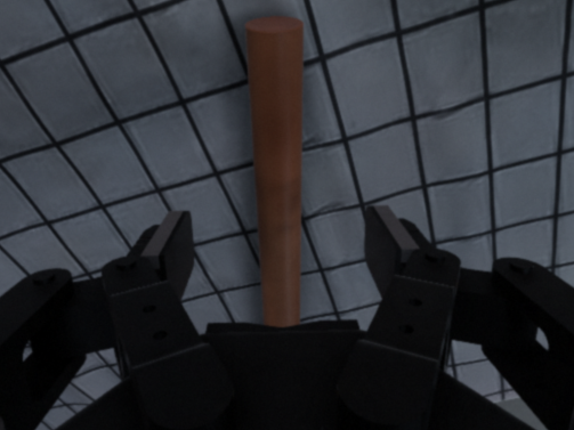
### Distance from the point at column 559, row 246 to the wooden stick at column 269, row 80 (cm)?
23.0

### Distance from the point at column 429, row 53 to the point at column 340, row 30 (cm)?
4.6

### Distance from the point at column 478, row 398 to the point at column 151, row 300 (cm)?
6.0

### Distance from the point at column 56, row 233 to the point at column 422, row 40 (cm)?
24.2

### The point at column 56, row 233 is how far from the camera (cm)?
27.4

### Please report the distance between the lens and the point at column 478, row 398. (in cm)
7.3

